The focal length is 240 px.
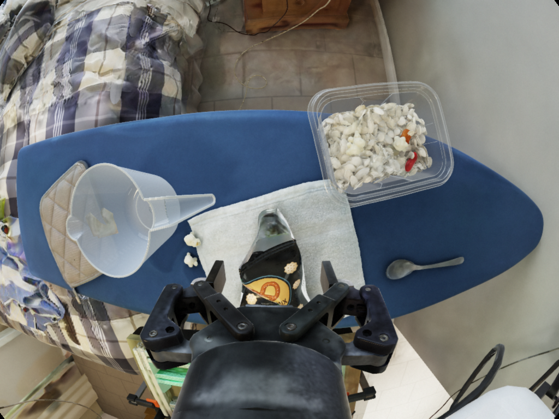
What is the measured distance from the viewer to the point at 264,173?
12.91 inches

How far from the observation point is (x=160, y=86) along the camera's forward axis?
2.184 feet

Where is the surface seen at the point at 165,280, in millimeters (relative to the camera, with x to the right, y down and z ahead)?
(-191, 118, 354)

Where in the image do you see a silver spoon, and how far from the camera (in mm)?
(396, 268), 343 mm

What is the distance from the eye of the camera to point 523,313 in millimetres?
363

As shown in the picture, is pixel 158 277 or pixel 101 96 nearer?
pixel 158 277

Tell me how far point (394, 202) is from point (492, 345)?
2.243 ft

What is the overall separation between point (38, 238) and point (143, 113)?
1.597 feet

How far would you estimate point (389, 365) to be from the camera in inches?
53.27

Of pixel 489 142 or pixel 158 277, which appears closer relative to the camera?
pixel 158 277

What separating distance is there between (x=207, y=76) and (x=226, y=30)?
338mm

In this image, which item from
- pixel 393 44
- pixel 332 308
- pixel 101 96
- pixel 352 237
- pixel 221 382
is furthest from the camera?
pixel 393 44

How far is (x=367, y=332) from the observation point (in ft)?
0.371

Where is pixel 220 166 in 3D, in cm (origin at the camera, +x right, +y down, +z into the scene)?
(-8.3, -6.1, 32.7)

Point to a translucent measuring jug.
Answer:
(126, 223)

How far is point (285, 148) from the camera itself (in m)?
0.323

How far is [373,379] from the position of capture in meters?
1.366

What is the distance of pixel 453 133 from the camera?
0.703m

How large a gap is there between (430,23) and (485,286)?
3.462 feet
